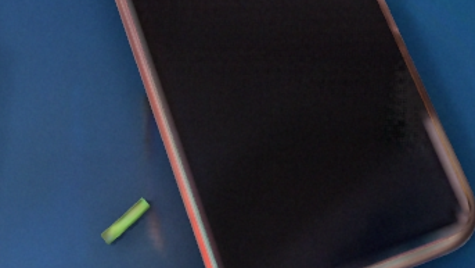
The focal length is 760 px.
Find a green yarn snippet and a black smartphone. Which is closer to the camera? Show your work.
Green yarn snippet: pixel (122, 225), depth ≈ 20.7 cm
Black smartphone: pixel (240, 2), depth ≈ 22.8 cm
Comparison: 20.7 < 22.8
Closer: green yarn snippet
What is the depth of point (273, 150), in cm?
21.3
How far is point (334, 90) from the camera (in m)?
0.222
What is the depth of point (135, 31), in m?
0.221
